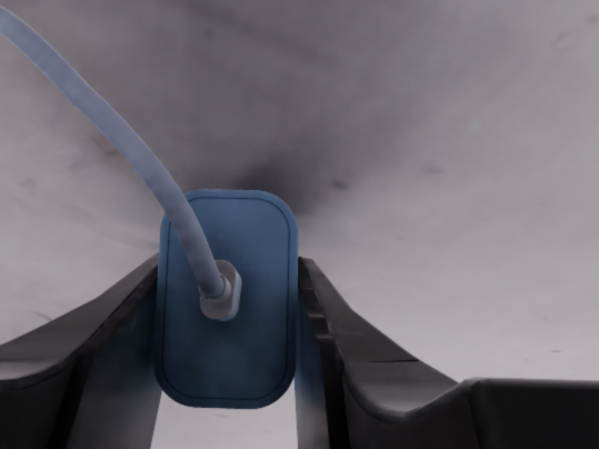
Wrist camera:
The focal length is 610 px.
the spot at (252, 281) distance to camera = 120 mm
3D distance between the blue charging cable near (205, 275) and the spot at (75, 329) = 22 mm
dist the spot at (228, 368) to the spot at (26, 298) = 112 mm
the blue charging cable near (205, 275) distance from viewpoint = 86 mm
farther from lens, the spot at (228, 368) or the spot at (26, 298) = the spot at (26, 298)
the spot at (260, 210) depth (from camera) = 122 mm
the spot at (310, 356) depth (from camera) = 101 mm
